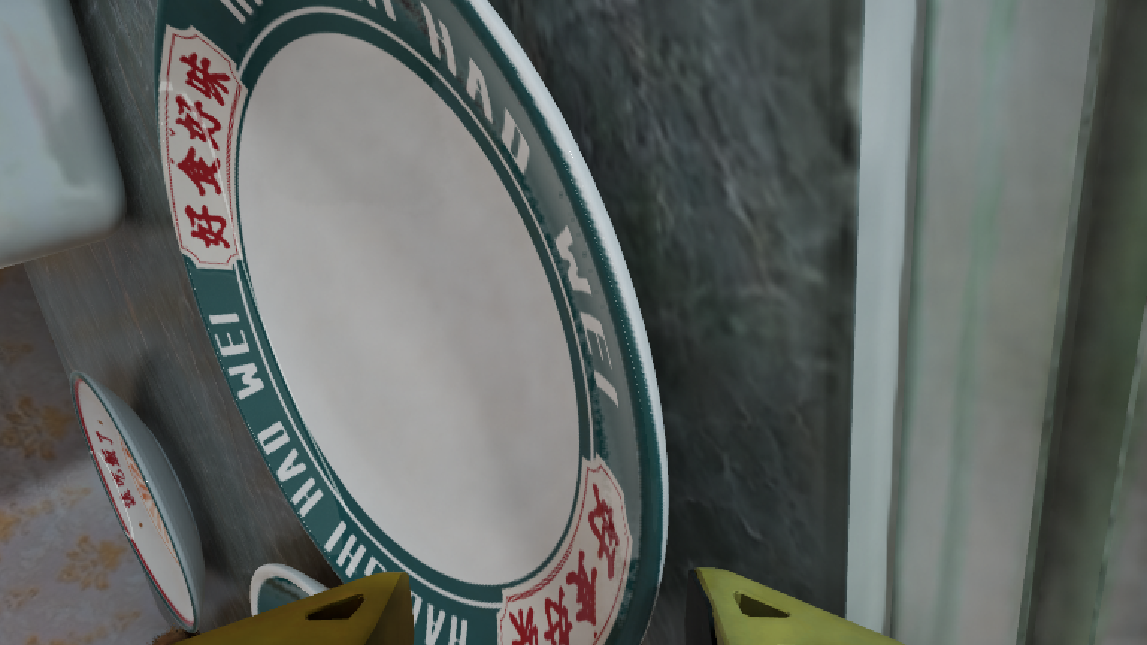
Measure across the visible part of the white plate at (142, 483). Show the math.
Physical size ≈ 15.3 cm
Edges: (85, 373), (202, 608)
Size in the image = √((202 − 85)² + (608 − 373)²) = 263 px
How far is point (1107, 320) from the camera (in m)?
0.101
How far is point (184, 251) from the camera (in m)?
0.217
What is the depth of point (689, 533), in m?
0.134
